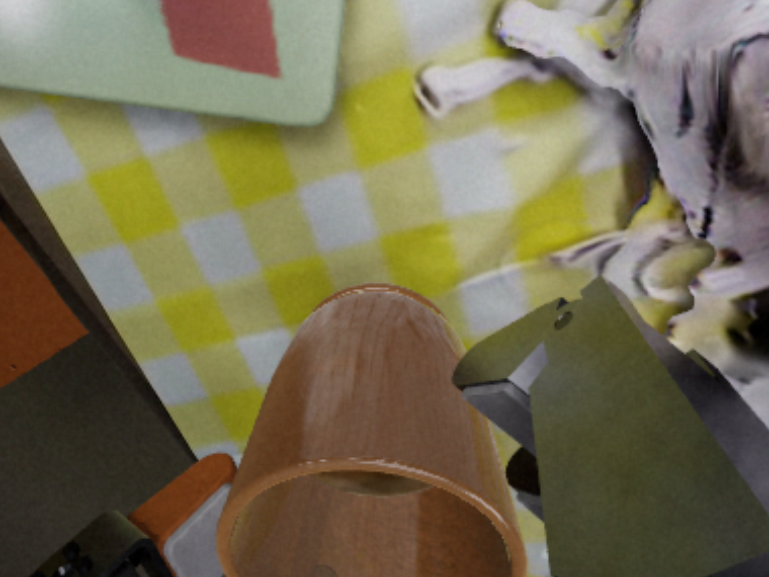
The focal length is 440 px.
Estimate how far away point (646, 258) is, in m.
0.193
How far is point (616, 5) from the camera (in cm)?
15.1
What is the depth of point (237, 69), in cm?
16.1
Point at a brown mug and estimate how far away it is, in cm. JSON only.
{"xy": [430, 531], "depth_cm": 14.9}
